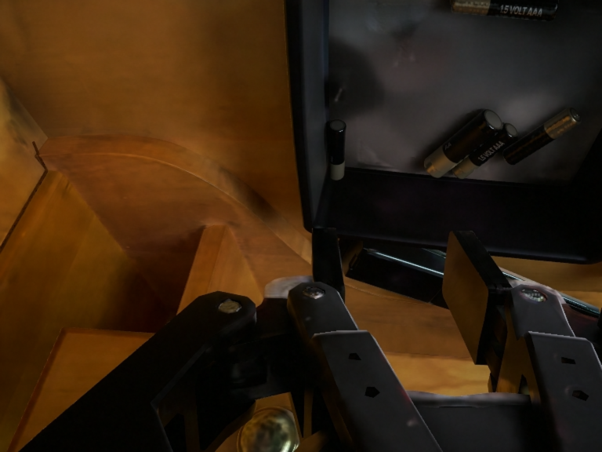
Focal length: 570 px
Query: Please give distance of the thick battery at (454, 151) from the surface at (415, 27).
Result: 2.9 inches.
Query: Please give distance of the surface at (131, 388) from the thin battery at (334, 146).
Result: 9.8 inches.
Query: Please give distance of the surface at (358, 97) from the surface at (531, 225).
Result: 4.9 inches.
